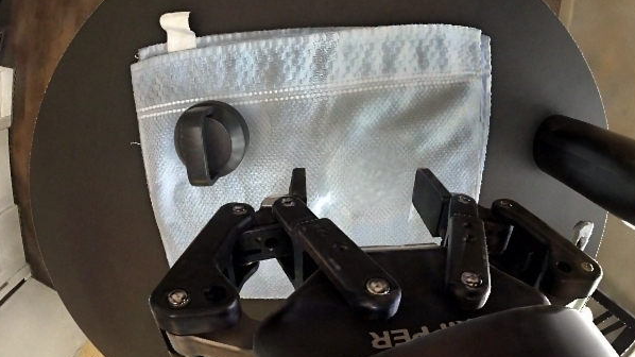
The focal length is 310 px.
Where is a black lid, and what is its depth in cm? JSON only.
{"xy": [198, 146], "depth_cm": 25.7}
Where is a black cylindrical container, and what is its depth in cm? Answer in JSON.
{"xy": [621, 162], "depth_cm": 19.4}
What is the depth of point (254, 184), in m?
0.355
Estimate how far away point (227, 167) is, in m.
0.298
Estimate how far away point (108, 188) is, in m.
0.364
